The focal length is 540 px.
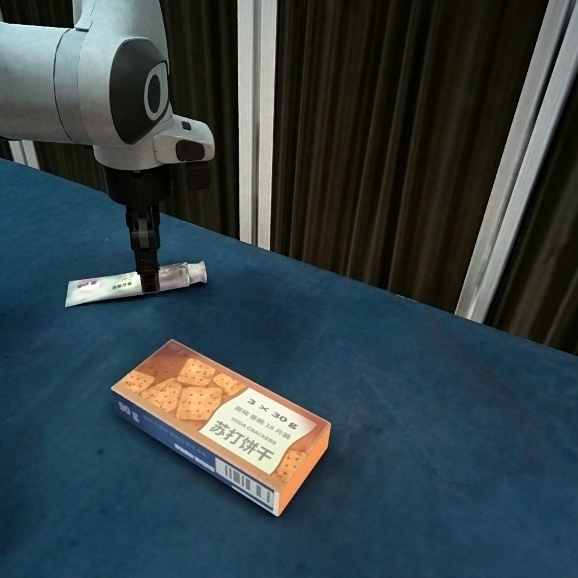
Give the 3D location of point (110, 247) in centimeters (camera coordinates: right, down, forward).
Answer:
(-26.2, -6.1, 79.0)

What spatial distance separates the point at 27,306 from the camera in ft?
2.221

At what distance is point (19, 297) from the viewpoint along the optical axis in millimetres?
690

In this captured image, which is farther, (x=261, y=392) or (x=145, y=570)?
(x=261, y=392)

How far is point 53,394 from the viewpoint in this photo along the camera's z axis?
56.9 cm

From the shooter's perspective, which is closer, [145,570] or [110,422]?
[145,570]

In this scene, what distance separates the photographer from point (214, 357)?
0.624 m

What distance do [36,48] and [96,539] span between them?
405 mm

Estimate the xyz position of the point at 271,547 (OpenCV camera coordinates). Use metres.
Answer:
(-0.014, 0.218, 0.452)

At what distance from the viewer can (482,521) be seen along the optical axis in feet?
1.577

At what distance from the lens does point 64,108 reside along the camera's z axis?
17.34 inches

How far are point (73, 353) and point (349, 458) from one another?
0.333 m

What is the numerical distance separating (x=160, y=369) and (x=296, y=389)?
0.148 meters

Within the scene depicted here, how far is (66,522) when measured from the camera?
46.1 cm

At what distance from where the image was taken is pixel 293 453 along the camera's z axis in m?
0.481

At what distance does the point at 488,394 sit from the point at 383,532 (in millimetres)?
215

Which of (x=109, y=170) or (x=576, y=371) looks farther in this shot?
(x=576, y=371)
